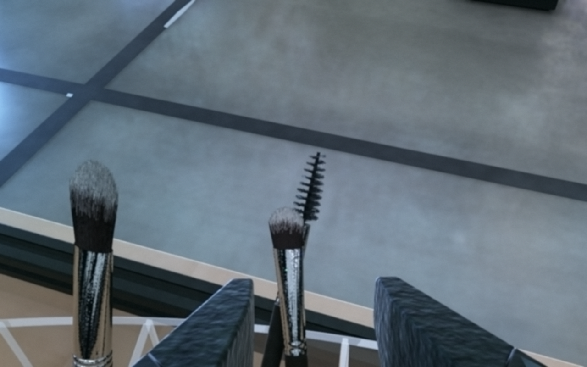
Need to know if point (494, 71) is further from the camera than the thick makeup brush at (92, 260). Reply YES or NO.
YES.
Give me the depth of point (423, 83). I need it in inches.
69.4 inches.
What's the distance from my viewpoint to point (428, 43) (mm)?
1941 millimetres.
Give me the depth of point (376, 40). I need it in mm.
1958 millimetres.
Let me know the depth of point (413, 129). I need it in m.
1.597 metres.
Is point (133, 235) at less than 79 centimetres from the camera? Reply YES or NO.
NO.
